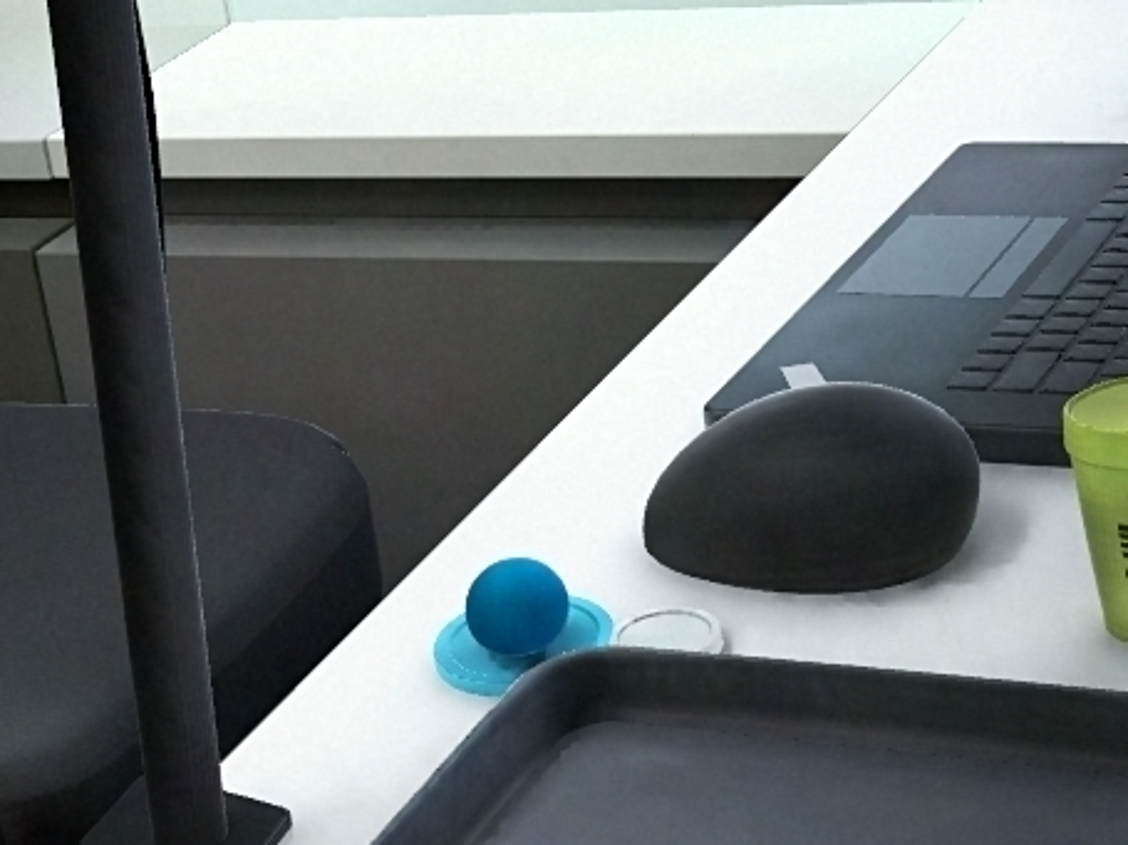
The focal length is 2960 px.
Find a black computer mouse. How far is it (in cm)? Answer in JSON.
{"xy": [787, 457], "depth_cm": 106.8}
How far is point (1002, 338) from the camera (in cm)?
122.1
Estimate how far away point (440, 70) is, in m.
2.292
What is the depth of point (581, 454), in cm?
122.6
